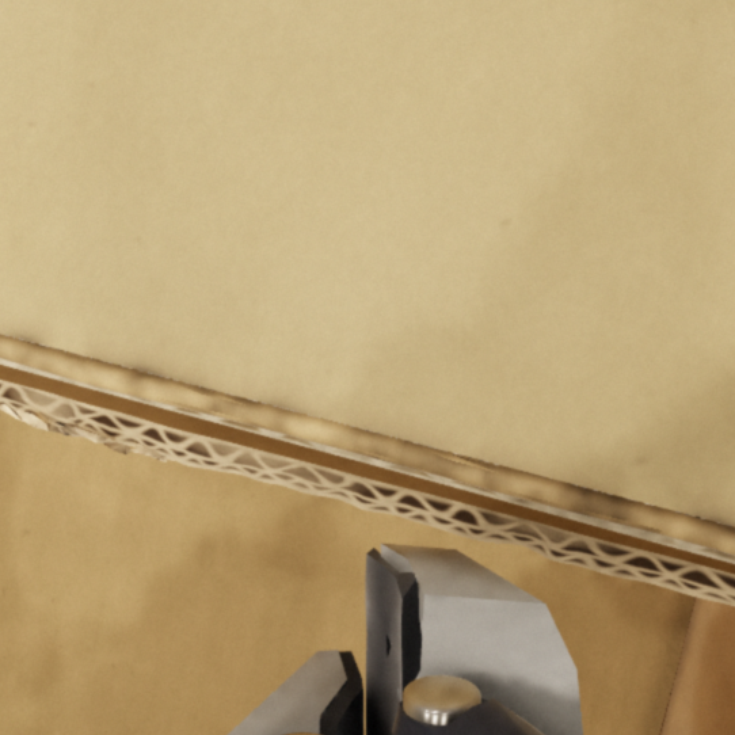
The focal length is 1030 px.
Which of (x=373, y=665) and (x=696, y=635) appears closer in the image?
(x=373, y=665)

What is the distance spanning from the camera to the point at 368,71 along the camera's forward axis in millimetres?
130

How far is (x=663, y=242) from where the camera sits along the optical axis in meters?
0.12

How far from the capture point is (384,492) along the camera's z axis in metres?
0.13

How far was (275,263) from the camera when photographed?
12.7 centimetres

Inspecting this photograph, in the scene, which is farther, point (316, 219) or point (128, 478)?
point (128, 478)

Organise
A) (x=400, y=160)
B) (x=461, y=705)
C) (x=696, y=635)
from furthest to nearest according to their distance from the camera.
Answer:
(x=696, y=635)
(x=400, y=160)
(x=461, y=705)

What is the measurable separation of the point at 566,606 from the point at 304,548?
7.4 centimetres

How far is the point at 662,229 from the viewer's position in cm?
11.9

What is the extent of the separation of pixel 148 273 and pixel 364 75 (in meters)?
0.04

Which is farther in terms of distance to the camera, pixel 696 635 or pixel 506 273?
pixel 696 635

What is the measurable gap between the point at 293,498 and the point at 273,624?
37 mm

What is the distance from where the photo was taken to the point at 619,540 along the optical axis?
0.407 feet

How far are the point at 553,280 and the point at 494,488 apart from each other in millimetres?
25

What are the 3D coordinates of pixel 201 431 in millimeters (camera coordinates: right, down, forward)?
(-22, 8, 136)

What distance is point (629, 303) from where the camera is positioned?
0.12 m

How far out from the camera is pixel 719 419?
114 millimetres

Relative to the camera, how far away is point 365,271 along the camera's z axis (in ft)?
0.41

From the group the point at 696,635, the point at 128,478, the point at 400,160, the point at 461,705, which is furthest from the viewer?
the point at 128,478

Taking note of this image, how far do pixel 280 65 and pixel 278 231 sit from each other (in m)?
0.02

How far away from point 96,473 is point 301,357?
7.77 inches

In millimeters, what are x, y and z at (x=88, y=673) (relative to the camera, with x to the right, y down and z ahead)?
(-83, 91, 309)

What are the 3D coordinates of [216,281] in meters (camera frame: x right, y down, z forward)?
(-0.019, -0.011, 0.128)
